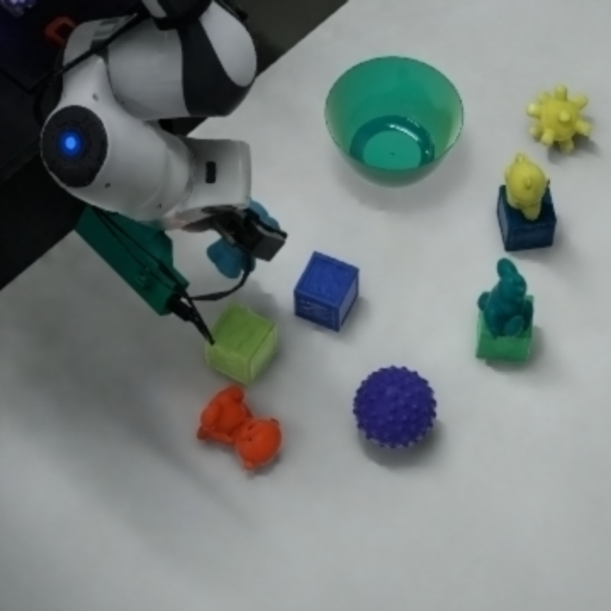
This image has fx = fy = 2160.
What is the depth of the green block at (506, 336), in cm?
228.0
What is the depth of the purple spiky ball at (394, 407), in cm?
223.8
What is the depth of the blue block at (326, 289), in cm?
235.1
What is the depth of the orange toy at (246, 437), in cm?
218.6
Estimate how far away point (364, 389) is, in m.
2.217
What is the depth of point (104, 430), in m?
2.243
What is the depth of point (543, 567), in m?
2.208
